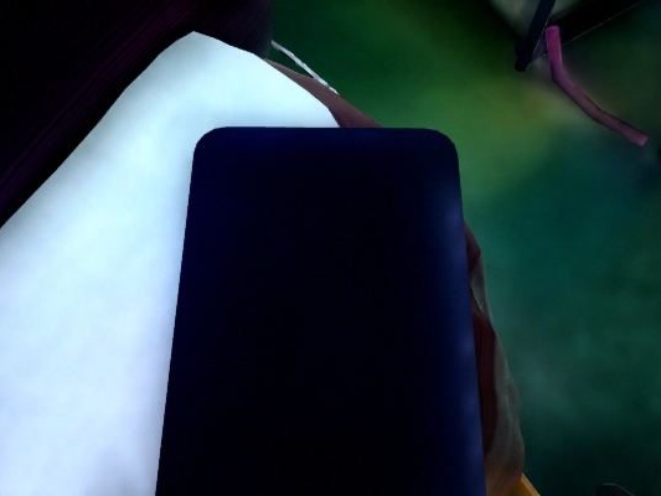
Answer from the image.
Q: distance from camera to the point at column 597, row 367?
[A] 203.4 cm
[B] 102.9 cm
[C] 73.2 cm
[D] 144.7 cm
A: B
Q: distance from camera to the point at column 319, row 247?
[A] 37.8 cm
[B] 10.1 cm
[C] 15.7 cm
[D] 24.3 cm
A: C
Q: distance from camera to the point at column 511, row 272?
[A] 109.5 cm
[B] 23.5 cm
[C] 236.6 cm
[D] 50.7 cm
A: A
